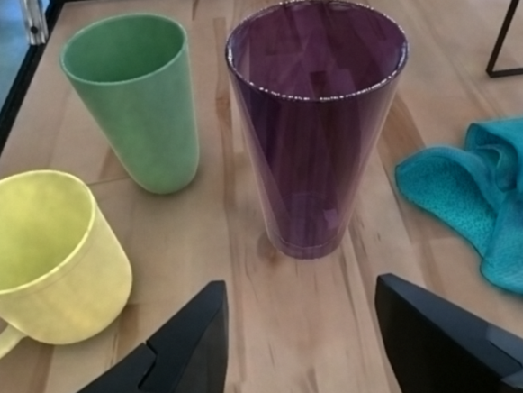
alignment offset from the gripper axis to the green cup at (x=122, y=54) (m; count right and up as positive): (-0.11, 0.06)
alignment offset from the gripper axis to the purple cup at (x=310, y=59) (m; count right and up as positive): (0.02, 0.06)
alignment offset from the gripper axis to the surface at (x=330, y=300) (m; count right and up as positive): (0.04, -0.10)
alignment offset from the gripper axis to the surface at (x=112, y=326) (m; use signs: + is right and up): (-0.11, -0.12)
